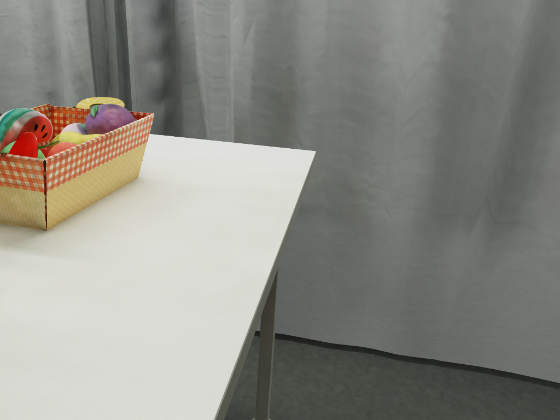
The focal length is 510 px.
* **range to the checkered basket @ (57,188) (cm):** 60.7
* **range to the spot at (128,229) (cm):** 64.0
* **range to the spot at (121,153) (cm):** 73.7
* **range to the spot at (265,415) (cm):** 121.9
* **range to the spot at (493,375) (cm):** 161.9
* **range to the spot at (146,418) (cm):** 35.4
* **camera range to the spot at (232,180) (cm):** 84.0
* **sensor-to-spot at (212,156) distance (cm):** 96.7
